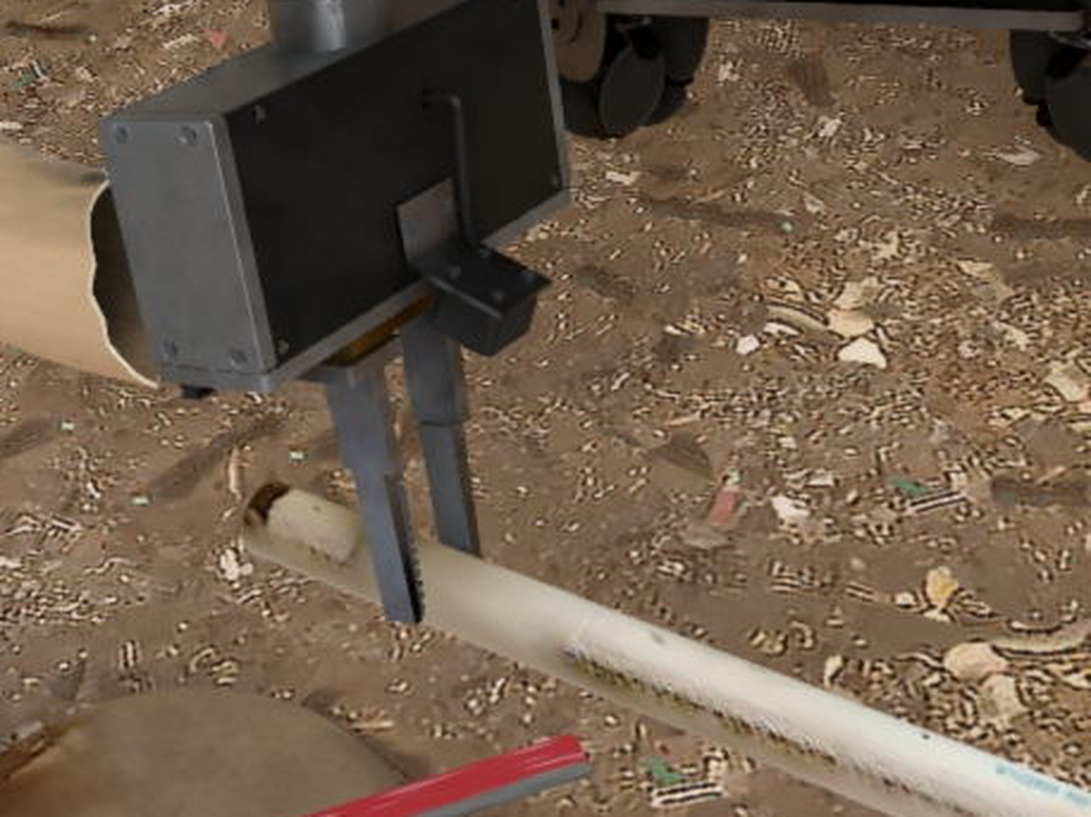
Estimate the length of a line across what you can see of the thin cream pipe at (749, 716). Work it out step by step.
True span ≈ 2.7 cm
Edges: (735, 752), (769, 668)
Span in the image = √((769 - 735)² + (752 - 668)²) = 91 px
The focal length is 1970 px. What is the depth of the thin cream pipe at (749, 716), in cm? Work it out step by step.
Distance from the camera = focal length · true span / span in the image = 1970 · 2.7 / 91 = 58.5 cm
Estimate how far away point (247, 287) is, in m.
0.53
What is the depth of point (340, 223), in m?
0.55
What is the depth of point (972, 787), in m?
0.54
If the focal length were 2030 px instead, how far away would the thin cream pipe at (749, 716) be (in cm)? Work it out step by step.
Distance from the camera = focal length · true span / span in the image = 2030 · 2.7 / 91 = 60.2 cm
